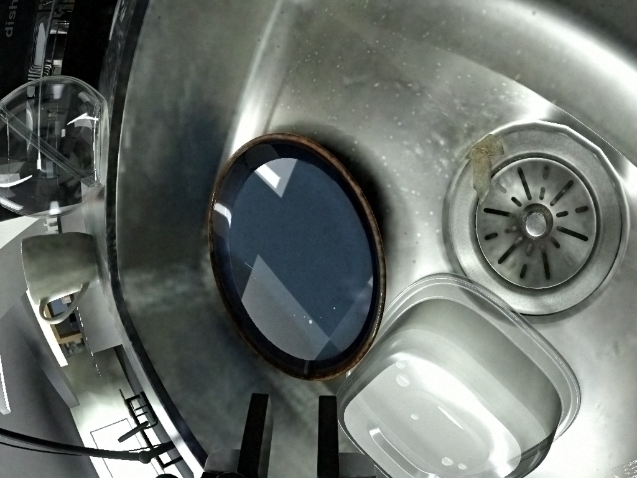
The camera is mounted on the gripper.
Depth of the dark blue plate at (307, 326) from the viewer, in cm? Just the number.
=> 26.1
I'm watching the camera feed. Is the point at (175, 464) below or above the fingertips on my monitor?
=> below
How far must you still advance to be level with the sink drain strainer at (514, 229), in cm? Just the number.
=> 8.2
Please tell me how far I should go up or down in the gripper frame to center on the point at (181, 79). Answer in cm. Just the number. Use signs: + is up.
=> 15.8
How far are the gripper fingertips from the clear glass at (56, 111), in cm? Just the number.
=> 23.3
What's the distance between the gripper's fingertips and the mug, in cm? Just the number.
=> 36.2
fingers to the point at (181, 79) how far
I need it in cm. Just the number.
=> 24.9
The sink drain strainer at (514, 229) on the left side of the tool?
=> no
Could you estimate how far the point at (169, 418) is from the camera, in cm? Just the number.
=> 21.8
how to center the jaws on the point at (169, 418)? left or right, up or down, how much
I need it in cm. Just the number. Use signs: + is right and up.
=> [-12.7, -12.4]
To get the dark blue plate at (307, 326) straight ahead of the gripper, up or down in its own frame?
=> down
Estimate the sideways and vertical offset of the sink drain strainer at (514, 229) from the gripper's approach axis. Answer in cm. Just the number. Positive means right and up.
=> [14.0, 5.3]
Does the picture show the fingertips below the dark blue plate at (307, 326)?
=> yes
